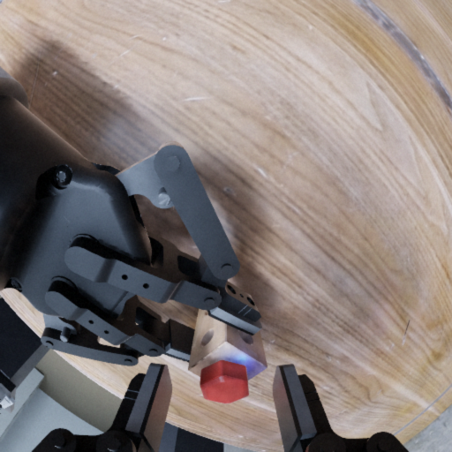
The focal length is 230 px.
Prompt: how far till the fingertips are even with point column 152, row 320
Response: 40 millimetres

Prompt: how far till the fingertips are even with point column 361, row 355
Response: 80 millimetres

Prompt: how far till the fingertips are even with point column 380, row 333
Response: 81 millimetres

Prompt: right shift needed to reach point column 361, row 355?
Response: yes

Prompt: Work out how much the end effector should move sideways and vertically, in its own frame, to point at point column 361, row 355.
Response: right: 140 millimetres, down: 83 millimetres

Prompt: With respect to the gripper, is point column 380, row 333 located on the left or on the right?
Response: right

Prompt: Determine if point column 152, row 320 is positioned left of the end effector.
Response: yes

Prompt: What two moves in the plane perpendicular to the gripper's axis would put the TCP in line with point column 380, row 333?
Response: right: 154 millimetres, down: 56 millimetres

